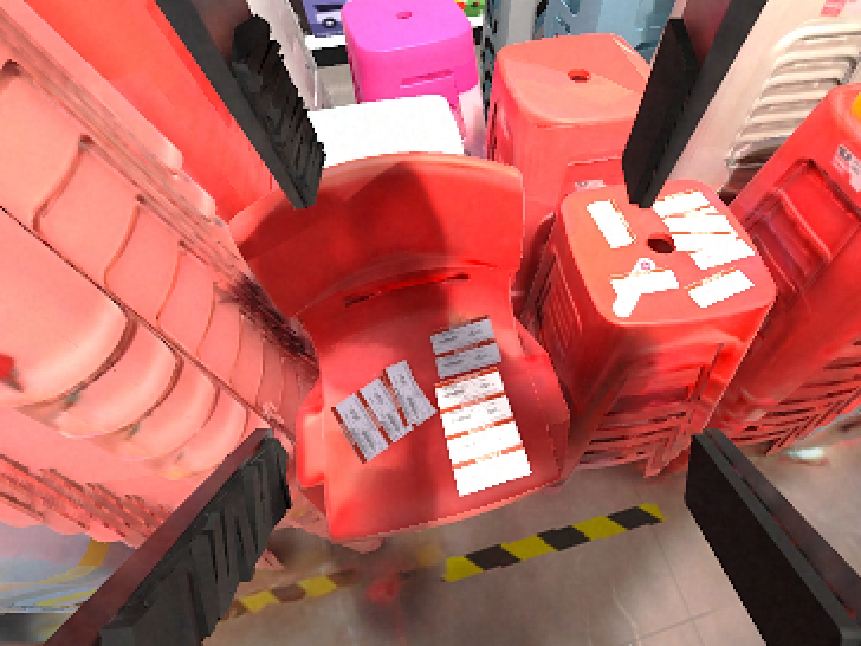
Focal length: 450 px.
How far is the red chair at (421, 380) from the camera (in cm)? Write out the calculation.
Actual span ≈ 44.5 cm
Edge pixels: (363, 156), (458, 520)
Apparent span = √((458 − 363)² + (520 − 156)²) = 376 px
Distance = focal length × actual span / apparent span = 450 × 44.5 / 376 = 53.3 cm
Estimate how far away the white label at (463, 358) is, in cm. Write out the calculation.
Actual span ≈ 9.3 cm
Edge pixels: (437, 366), (498, 349)
Apparent span = √((498 − 437)² + (366 − 349)²) = 63 px
Distance = focal length × actual span / apparent span = 450 × 9.3 / 63 = 66.4 cm
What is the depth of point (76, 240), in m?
0.38
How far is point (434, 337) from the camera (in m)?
0.69
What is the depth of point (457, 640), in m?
1.04
